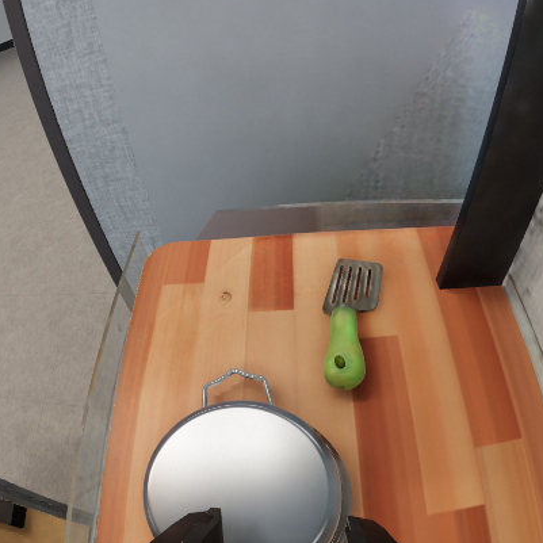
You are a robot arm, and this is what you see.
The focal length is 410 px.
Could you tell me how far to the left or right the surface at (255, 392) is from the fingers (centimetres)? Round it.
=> 2 centimetres left.
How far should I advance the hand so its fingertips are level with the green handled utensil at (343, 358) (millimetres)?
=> Around 74 millimetres.
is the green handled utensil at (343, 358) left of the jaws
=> No.
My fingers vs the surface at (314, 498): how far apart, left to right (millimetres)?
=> 11 millimetres right.
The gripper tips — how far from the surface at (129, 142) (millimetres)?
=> Around 328 millimetres.
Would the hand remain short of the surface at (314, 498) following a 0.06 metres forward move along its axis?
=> No.
